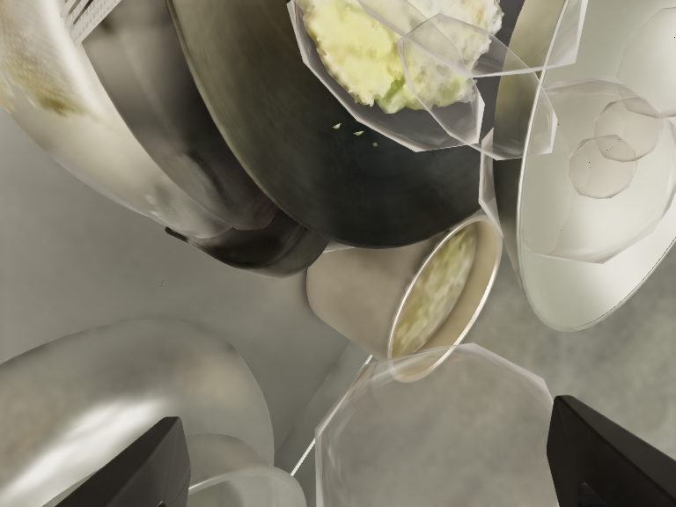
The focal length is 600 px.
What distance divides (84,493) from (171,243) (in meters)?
0.41

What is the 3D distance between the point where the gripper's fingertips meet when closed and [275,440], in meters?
0.67

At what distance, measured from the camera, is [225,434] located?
1.626ft

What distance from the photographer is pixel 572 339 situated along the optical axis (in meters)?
0.67

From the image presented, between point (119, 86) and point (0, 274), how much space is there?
178 mm

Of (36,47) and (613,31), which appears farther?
(613,31)

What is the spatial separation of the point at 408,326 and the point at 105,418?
13.17 inches

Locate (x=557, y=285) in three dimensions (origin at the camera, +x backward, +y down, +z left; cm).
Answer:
(-33.2, 1.8, -12.2)

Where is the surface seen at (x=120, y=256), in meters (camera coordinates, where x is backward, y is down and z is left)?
(-0.451, 0.002, 0.164)

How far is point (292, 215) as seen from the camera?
0.915 ft

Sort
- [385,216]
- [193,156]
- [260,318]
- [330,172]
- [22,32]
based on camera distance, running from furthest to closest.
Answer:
[260,318], [385,216], [330,172], [193,156], [22,32]

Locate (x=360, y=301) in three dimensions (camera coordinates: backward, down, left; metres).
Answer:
(-0.583, 0.047, -0.022)

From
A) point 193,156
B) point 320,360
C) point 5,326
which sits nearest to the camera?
point 193,156

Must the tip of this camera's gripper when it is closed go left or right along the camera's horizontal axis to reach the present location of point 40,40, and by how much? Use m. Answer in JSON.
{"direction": "left", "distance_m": 0.142}

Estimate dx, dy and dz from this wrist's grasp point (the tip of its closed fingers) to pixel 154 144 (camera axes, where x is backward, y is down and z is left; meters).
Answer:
(-0.204, -0.090, 0.102)

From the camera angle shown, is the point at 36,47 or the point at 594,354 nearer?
the point at 36,47

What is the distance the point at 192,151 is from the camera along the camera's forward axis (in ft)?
1.04

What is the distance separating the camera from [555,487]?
0.11 m

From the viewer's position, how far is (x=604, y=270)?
14.32 inches

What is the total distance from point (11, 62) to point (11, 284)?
0.16m

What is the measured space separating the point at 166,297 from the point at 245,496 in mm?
198

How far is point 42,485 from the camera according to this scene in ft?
1.26

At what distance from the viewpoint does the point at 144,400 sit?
43.9 centimetres

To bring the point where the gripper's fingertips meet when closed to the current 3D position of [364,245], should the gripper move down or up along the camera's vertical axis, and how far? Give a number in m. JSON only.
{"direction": "up", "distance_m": 0.038}

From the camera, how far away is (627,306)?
25.97 inches

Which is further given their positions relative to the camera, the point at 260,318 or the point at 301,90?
the point at 260,318

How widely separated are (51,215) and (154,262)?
0.320 feet
